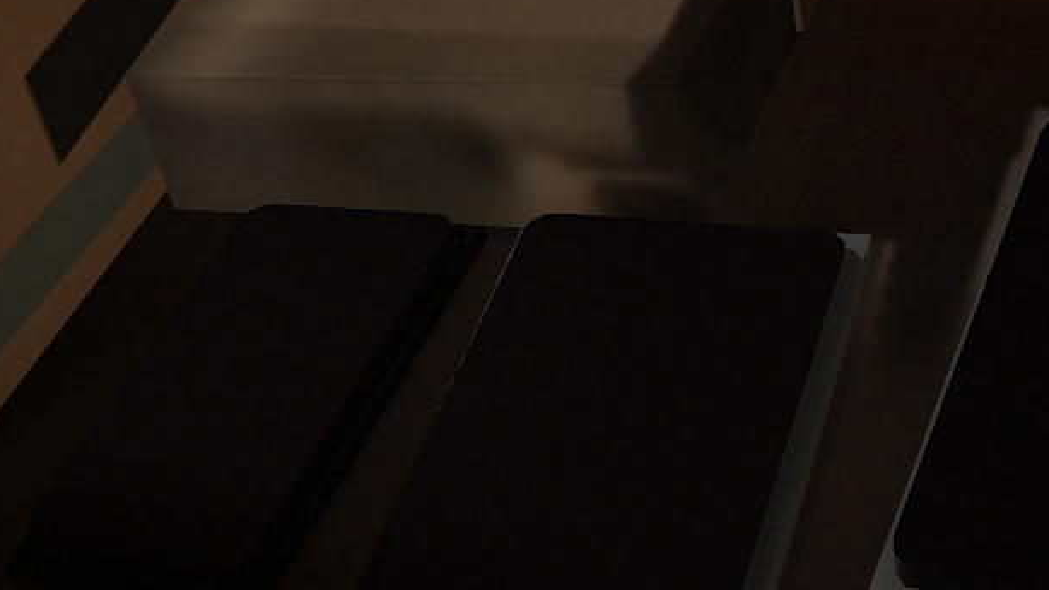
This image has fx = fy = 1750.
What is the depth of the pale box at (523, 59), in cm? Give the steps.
Actual size ≈ 20.4 cm
Endpoints: (138, 59), (787, 59)
Apparent size = 787 - 138 = 649 px
Depth = focal length × actual size / apparent size = 1750 × 20.4 / 649 = 55.0 cm
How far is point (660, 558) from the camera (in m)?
0.416
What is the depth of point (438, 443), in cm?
46.2
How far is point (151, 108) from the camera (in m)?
0.557
